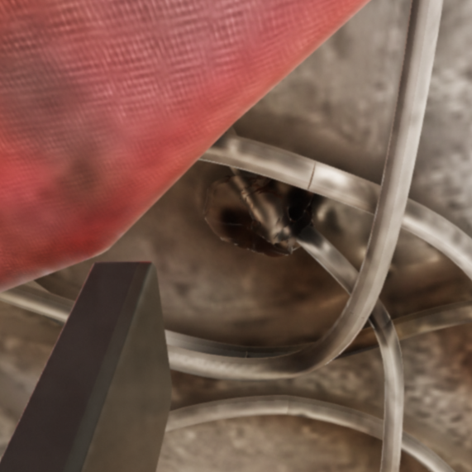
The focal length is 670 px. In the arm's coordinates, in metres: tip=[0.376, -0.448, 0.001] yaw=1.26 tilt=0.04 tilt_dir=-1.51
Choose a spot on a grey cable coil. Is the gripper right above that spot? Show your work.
Grey cable coil: at (378, 426)
Where the gripper would land: (328, 79)
Gap right in the picture ≈ 0.020 m
Gap up in the picture ≈ -0.114 m
Picture right, in the arm's axes = (cos(yaw), sin(yaw)) = (cos(1.26), sin(1.26)) = (0.306, 0.952)
Picture up, in the arm's axes = (-sin(yaw), cos(yaw)) = (-0.952, 0.306)
Move = gap right × picture right + gap up × picture up = 0.020 × (0.306, 0.952) + (-0.114) × (-0.952, 0.306) = (0.115, -0.016) m
New position = tip + move = (0.376, -0.448) + (0.115, -0.016) = (0.491, -0.464) m
Distance to move = √(0.115² + (-0.016)²) = 0.116 m
Lined up (within 0.02 m)? 0.116 ≥ 0.02, so no
